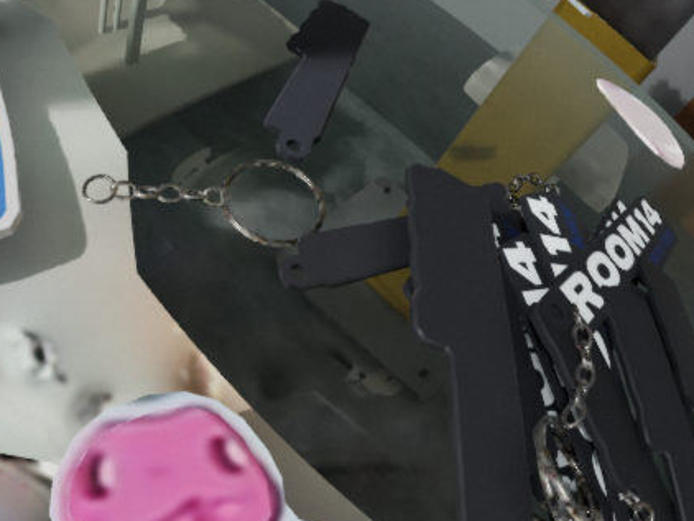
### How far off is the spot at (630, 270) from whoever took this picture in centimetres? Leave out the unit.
11.4

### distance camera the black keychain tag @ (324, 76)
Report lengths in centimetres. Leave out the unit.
13.8

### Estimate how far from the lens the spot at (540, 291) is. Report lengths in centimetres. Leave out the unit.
10.3

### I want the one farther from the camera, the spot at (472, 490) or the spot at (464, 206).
spot at (464, 206)

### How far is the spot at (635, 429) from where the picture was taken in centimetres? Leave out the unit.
8.6

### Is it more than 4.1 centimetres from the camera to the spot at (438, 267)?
yes

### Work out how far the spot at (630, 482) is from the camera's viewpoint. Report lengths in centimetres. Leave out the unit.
7.4

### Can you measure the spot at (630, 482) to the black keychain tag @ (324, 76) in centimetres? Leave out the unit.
13.6

